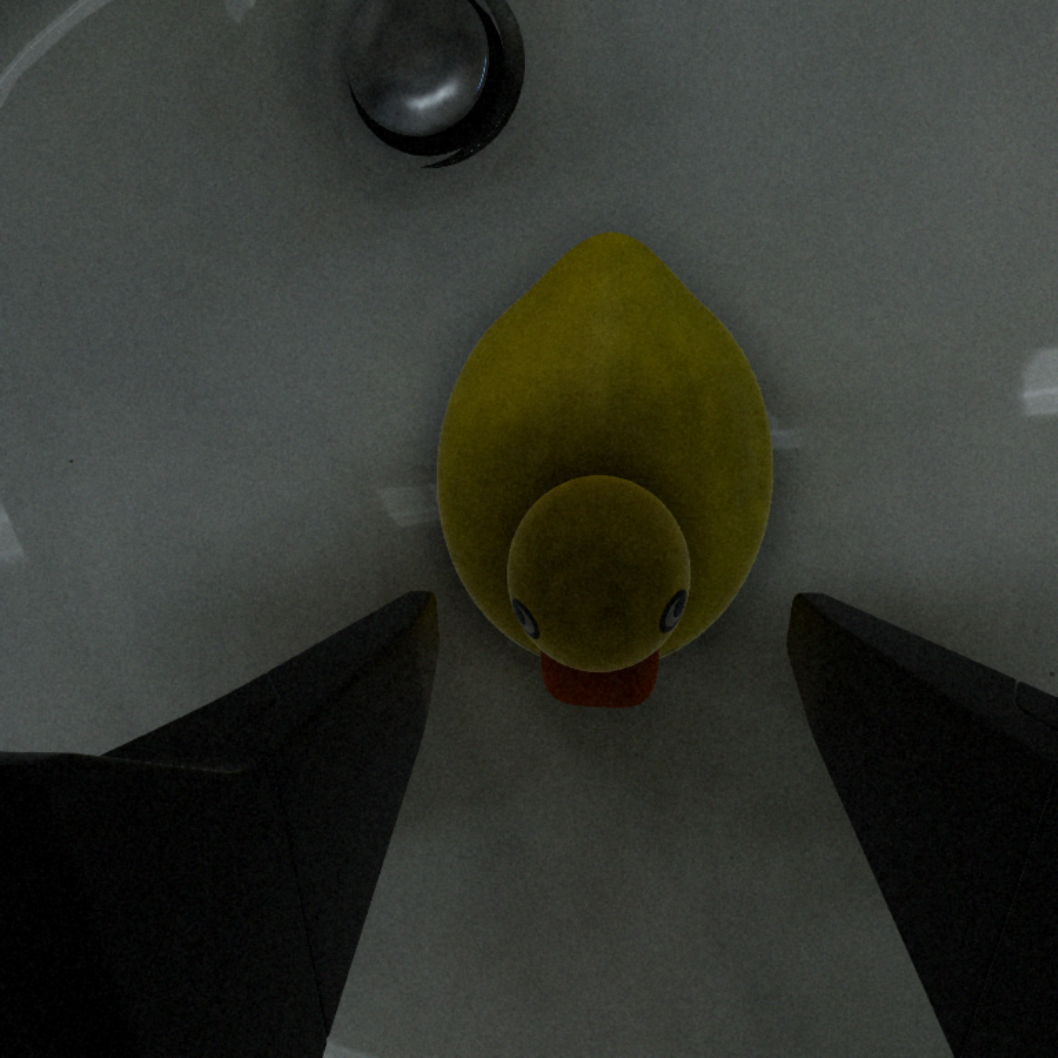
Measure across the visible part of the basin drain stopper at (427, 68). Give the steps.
Actual size ~ 3.4 cm
Edges: (347, 68), (487, 68)
Apparent size = 487 - 347 = 140 px
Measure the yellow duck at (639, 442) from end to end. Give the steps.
Actual size ~ 7.6 cm
Edges: (475, 602), (739, 345)
Apparent size = sqrt((739 - 475)**2 + (602 - 345)**2) = 368 px
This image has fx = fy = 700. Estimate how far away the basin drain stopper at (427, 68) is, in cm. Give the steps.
Distance from the camera = focal length * actual size / apparent size = 700 * 3.4 / 140 = 17.0 cm
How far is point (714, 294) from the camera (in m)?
0.17
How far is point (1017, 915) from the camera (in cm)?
6.1
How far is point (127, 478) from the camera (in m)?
0.18
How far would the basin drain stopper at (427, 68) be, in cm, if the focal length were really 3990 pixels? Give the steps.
Distance from the camera = focal length * actual size / apparent size = 3990 * 3.4 / 140 = 96.9 cm
